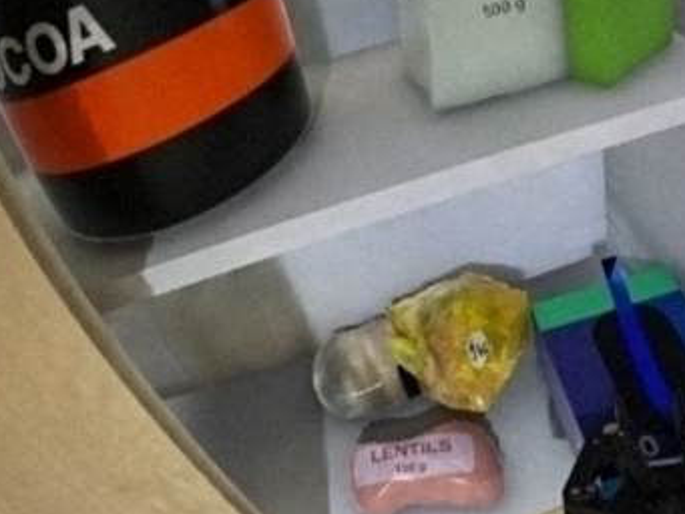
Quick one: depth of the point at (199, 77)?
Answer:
300 mm
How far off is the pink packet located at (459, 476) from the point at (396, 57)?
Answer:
338 mm
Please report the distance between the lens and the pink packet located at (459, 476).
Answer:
467 mm
